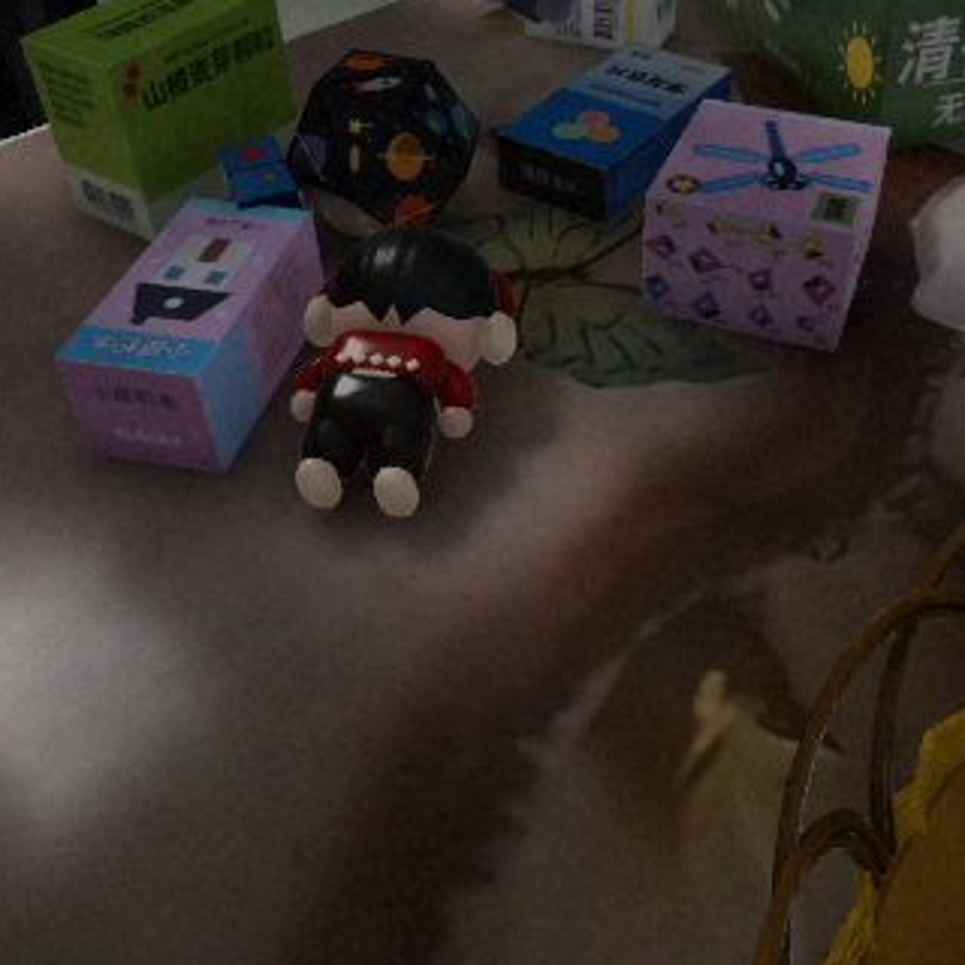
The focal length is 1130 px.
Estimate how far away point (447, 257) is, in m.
0.33
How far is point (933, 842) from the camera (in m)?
0.20
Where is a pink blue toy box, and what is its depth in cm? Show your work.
Pixel: (206, 309)
Edge pixels: (114, 455), (267, 205)
Size in pixels = sqrt((267 - 114)**2 + (455 - 205)**2) = 293 px
Real size ~ 9.3 cm
Distance = focal length * real size / size in pixels = 1130 * 9.3 / 293 = 35.9 cm
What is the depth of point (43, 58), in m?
0.39
